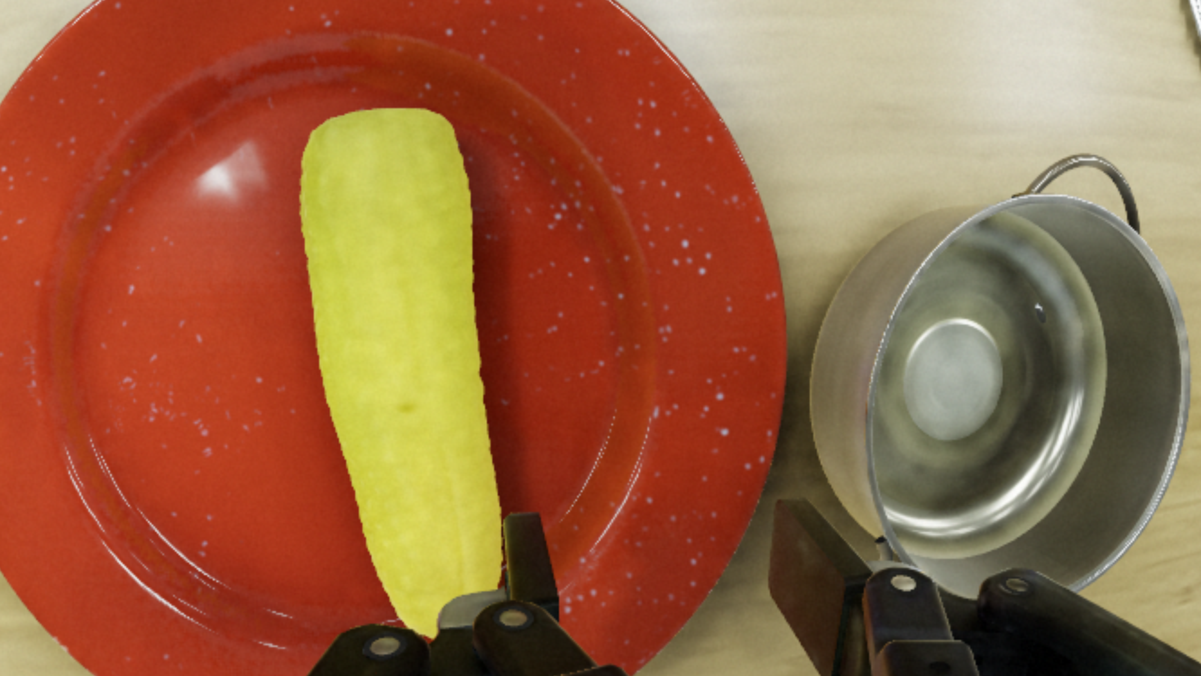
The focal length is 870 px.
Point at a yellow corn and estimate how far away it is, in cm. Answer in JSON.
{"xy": [410, 500], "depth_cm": 22.2}
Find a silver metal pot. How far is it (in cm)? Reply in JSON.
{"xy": [1014, 411], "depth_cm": 26.2}
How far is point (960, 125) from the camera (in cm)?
24.7
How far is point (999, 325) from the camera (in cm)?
25.7
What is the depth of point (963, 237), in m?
0.252
